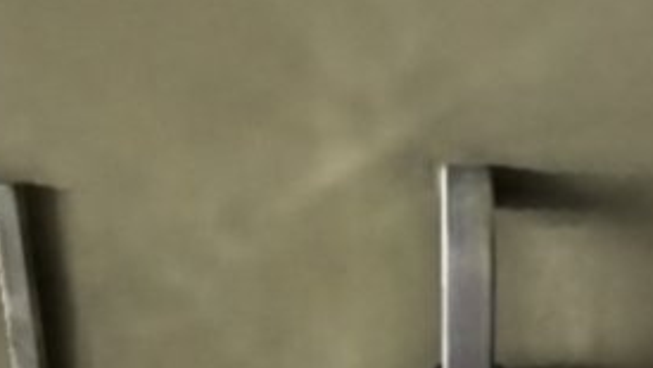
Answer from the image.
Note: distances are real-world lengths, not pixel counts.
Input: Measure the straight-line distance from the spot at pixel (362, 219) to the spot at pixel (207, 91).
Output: 4.1 centimeters
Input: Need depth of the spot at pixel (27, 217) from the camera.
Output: 17.9 centimeters
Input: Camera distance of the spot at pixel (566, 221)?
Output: 16.2 centimeters
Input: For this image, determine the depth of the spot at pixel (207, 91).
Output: 16.7 centimeters
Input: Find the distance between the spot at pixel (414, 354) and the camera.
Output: 17.4 centimeters
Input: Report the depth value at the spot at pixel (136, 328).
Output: 18.2 centimeters
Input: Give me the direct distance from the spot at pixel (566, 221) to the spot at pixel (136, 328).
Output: 9.6 centimeters
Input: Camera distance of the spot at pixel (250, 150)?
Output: 16.8 centimeters
